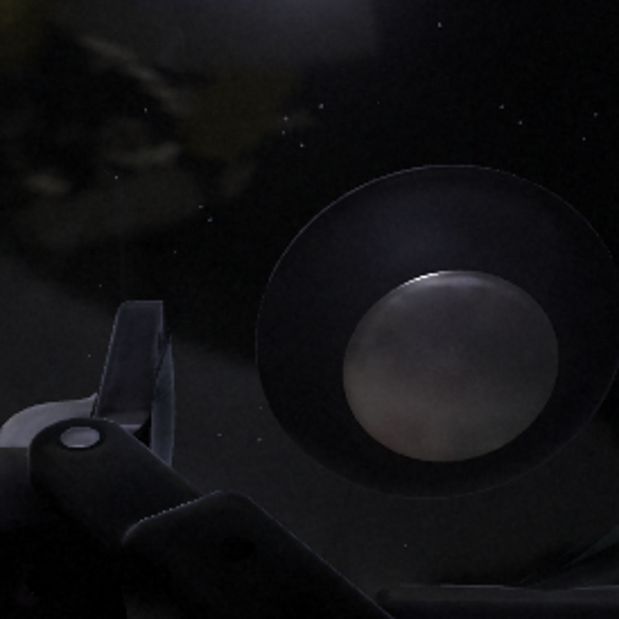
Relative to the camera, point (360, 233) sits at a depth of one hundred forty-eight millimetres.
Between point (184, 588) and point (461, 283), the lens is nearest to point (184, 588).
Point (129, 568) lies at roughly ninety-five millimetres from the camera.
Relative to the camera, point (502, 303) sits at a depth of one hundred forty-eight millimetres.
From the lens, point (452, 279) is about one hundred forty-six millimetres away.
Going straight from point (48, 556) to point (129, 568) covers nineteen millimetres.
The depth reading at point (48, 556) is one hundred ten millimetres.
